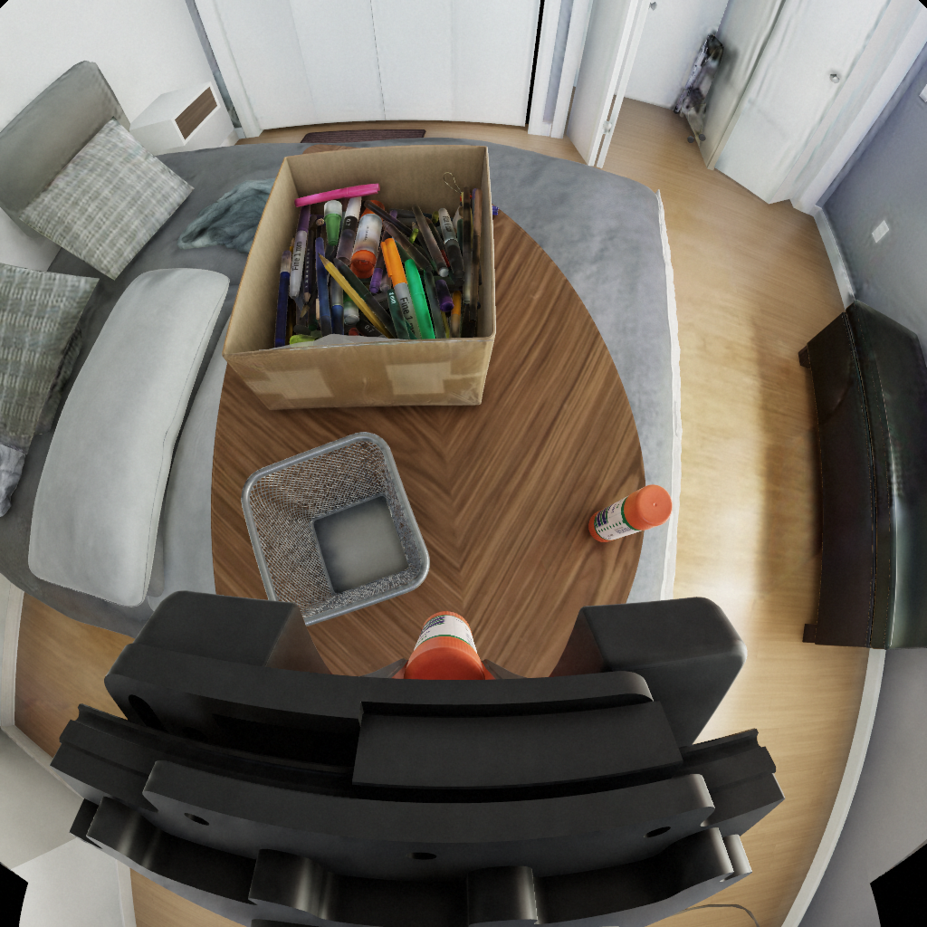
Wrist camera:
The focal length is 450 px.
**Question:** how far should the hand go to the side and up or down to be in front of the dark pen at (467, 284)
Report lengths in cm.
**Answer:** right 1.8cm; up 12.0cm

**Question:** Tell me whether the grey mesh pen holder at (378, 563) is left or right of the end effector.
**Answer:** left

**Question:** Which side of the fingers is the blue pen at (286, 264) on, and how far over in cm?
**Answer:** left 15.0cm

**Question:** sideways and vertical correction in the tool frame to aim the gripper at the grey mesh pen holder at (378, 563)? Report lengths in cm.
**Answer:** left 5.6cm; down 8.8cm

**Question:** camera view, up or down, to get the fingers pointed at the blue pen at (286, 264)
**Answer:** up

